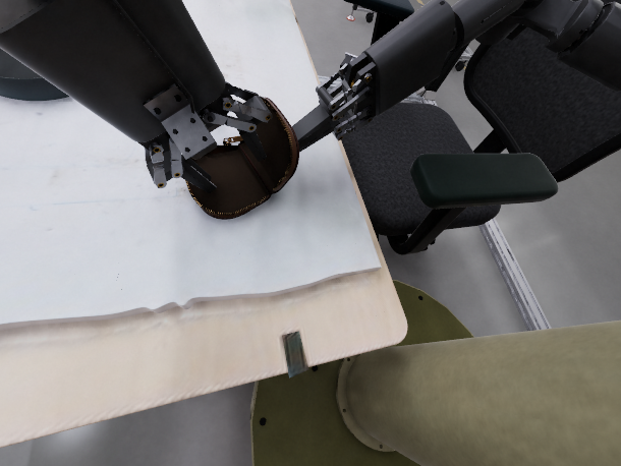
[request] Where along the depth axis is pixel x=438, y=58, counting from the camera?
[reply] 30.7 centimetres
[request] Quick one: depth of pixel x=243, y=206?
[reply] 33.2 centimetres
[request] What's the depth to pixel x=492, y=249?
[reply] 121.7 centimetres
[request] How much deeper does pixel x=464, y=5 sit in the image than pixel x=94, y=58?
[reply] 14.1 centimetres
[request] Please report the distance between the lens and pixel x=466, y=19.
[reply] 28.9 centimetres
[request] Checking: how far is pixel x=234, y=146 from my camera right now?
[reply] 36.2 centimetres
